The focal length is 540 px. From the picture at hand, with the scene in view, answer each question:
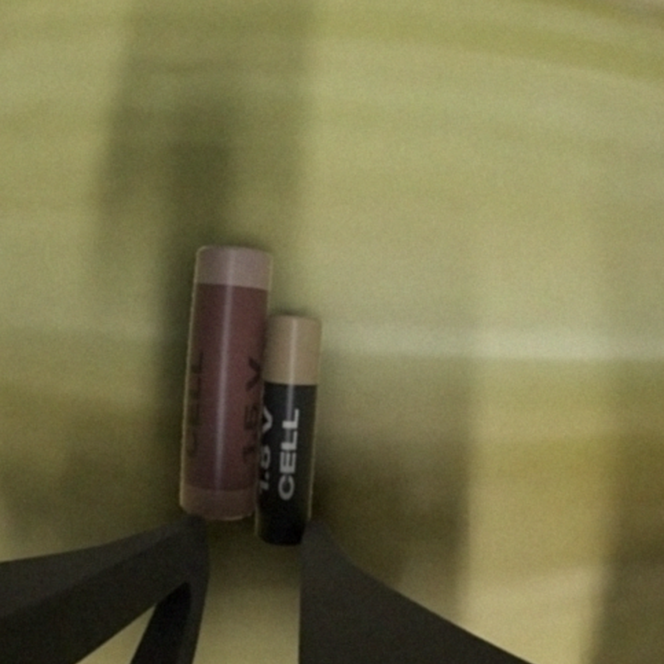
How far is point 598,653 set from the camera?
0.346 feet

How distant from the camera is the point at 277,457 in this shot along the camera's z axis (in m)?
0.096

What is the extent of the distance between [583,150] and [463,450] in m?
0.071

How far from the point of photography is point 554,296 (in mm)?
106

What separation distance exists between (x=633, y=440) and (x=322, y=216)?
8.4 cm

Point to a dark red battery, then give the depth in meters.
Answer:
[215, 491], 0.092 meters

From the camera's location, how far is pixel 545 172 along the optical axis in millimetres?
106

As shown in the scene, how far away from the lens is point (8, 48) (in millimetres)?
106

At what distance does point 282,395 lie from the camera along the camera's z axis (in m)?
0.096

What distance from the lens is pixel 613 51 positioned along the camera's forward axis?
106 millimetres

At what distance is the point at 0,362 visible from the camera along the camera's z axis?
0.346 ft

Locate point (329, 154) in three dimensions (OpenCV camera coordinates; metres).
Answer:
(-0.001, -0.036, 0.106)

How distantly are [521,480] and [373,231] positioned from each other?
0.061m

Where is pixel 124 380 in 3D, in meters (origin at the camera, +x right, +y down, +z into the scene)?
(-0.043, 0.011, 0.105)

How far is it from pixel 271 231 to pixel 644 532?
0.109 meters
